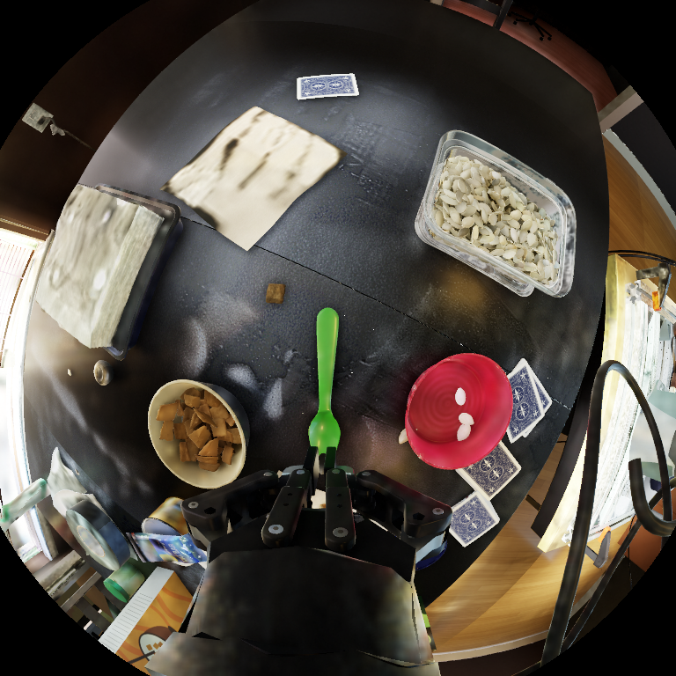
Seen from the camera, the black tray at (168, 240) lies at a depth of ten inches.
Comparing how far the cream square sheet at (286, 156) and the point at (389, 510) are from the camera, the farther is the cream square sheet at (286, 156).
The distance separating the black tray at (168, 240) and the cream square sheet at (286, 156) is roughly seven inches.
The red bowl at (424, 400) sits eleven inches from the camera.
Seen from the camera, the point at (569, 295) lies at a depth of eleven inches.
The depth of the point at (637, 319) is ten inches.
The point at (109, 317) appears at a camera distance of nine inches.
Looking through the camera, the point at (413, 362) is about eleven inches away.
